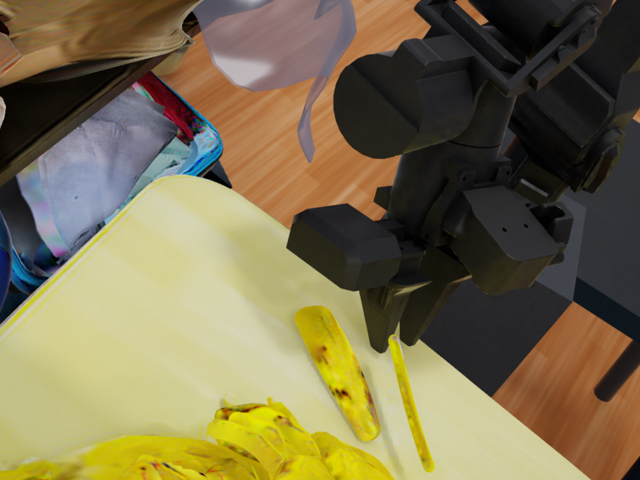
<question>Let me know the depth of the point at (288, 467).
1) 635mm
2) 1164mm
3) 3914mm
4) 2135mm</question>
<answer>1</answer>
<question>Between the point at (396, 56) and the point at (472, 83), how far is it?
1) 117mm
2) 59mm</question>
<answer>2</answer>
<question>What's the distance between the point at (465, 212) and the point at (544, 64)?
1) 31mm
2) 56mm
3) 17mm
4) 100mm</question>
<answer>4</answer>
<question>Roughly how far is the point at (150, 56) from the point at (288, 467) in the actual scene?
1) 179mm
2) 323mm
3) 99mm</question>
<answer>2</answer>
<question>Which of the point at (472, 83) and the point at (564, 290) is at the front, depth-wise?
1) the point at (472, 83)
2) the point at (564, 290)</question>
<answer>1</answer>
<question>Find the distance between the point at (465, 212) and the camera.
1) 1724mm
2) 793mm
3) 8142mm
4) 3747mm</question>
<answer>2</answer>
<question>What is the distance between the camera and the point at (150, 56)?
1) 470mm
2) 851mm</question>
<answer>2</answer>
